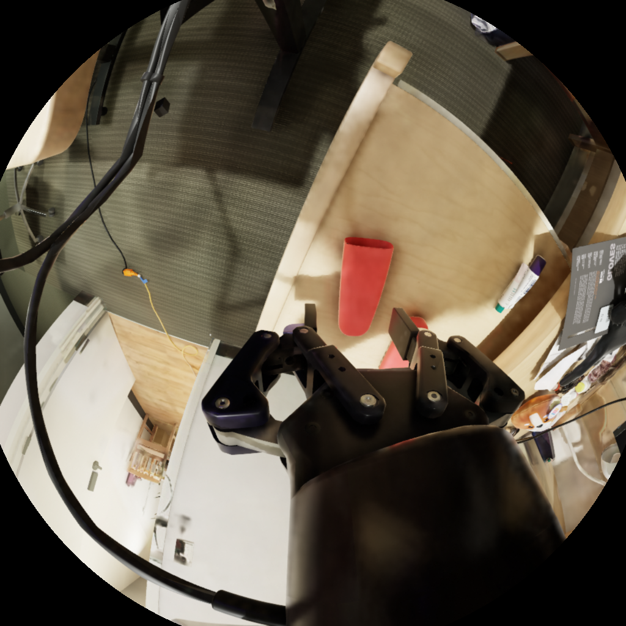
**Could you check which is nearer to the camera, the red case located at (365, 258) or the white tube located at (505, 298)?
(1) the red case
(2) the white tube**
(1) the red case

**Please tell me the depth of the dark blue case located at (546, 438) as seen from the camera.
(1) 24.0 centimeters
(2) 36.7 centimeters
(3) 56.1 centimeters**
(2) 36.7 centimeters

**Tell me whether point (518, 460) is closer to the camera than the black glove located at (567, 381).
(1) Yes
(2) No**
(1) Yes

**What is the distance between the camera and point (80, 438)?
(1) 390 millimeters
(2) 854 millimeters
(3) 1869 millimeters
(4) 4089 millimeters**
(2) 854 millimeters

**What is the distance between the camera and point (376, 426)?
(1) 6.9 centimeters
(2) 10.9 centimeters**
(1) 6.9 centimeters

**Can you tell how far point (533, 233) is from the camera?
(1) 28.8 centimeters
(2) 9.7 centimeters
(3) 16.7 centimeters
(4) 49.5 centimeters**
(3) 16.7 centimeters

